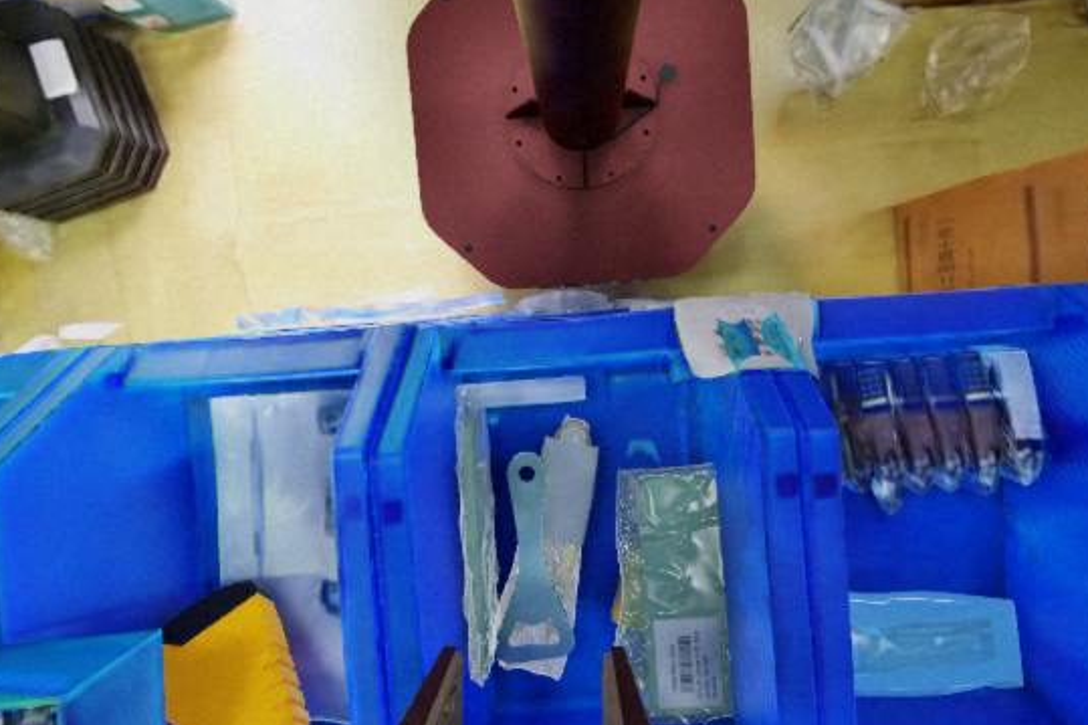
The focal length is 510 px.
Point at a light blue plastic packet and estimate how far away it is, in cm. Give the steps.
Pixel: (965, 647)
Edge pixels: (935, 591), (935, 694)
Size in pixels = 694 − 591 = 103 px
Actual size ≈ 4.2 cm
Distance = focal length × actual size / size in pixels = 510 × 4.2 / 103 = 20.8 cm
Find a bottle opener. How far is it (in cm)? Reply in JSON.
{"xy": [537, 588], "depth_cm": 21.0}
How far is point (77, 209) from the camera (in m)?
1.08
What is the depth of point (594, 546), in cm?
21.9
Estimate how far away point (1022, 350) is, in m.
0.19
